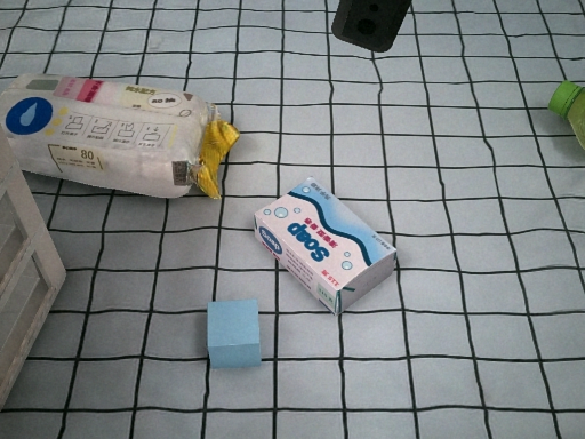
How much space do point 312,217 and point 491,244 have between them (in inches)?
5.97

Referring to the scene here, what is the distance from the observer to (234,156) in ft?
2.007

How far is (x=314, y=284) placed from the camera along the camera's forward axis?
1.665 feet

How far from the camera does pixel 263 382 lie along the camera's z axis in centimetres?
47.6

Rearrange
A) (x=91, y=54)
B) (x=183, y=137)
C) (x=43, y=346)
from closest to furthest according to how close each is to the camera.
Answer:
(x=43, y=346) < (x=183, y=137) < (x=91, y=54)

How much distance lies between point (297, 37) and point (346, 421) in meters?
0.419

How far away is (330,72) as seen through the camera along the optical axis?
68.3 cm

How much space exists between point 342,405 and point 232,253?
151 mm

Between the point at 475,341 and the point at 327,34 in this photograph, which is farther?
the point at 327,34

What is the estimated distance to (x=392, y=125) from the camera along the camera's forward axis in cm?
63.7

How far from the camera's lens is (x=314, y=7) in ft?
2.465

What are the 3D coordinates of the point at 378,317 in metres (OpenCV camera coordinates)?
(0.065, 0.073, 0.507)

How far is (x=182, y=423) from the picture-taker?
0.457 meters

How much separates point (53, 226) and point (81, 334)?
10.8cm

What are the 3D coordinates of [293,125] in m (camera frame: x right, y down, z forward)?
(0.001, -0.089, 0.637)

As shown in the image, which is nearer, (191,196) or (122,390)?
(122,390)

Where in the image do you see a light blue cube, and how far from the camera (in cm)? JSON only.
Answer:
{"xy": [224, 345], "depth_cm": 45.6}

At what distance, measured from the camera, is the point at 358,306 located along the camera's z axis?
515mm

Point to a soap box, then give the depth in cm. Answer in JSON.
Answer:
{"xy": [342, 269], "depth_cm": 49.5}
